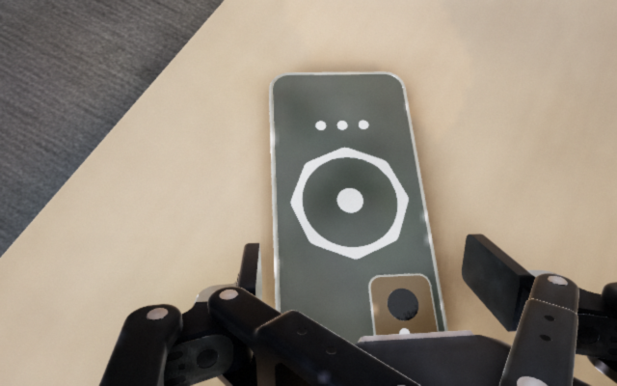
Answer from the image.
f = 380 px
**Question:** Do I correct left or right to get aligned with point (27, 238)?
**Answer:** left

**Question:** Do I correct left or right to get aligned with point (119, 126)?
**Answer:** left

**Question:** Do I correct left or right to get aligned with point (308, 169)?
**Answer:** left

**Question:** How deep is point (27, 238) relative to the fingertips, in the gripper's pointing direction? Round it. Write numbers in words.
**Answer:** two centimetres

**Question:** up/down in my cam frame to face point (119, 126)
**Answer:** up

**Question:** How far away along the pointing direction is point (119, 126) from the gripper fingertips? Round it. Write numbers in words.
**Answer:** six centimetres

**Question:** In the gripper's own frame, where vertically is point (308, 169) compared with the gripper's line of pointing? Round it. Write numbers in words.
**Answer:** three centimetres up

